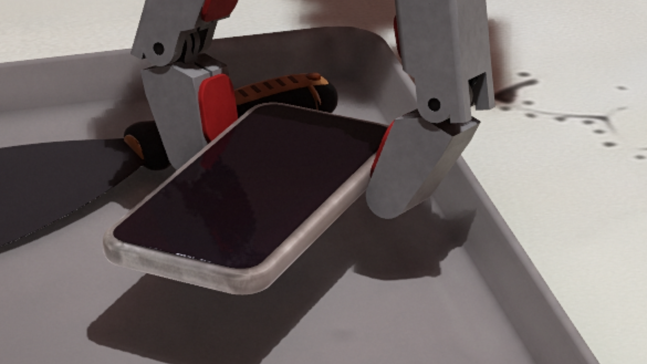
How far does the black phone at (222, 243) lie from the point of view of this shot?
roughly 36.0 in
Which of the point at (237, 83) and the point at (184, 236) is at the greater distance from the camera?
the point at (237, 83)
is the black scraper spatula at (2, 215) further away than 25 in from cam
Answer yes or no.
yes
Looking at this photo, what's the depth of the point at (416, 226)?
roughly 40.6 in
What's the camera depth reading for the point at (480, 18)?
roughly 37.8 in
